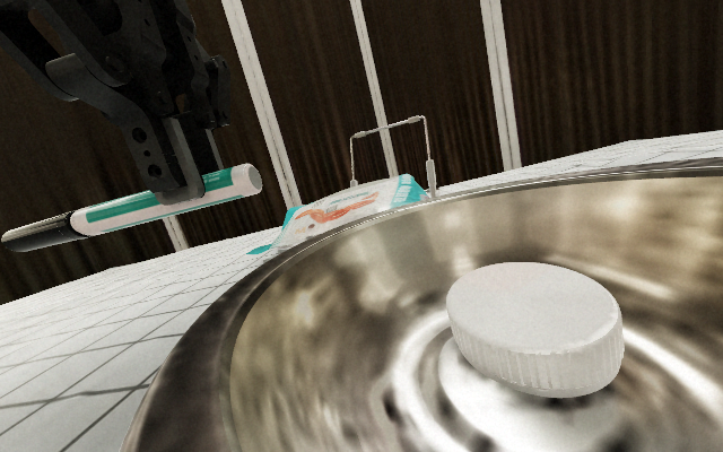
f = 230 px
the green marker at pixel column 103, row 213 range from camera: 12 centimetres
point column 306, row 158 minus the black marker cap at pixel column 54, row 231 depth: 76 centimetres
closer: point column 107, row 434 or the metal wire stand at pixel column 433, row 181: point column 107, row 434
lens-to-point column 145, row 245 distance: 81 centimetres
estimated 3D distance, the green marker at pixel column 103, row 213 to the black marker cap at pixel column 54, row 231: 3 centimetres
the metal wire stand at pixel column 433, row 181 / point column 662, row 128 distance: 56 centimetres
point column 148, row 341 z-depth: 14 centimetres
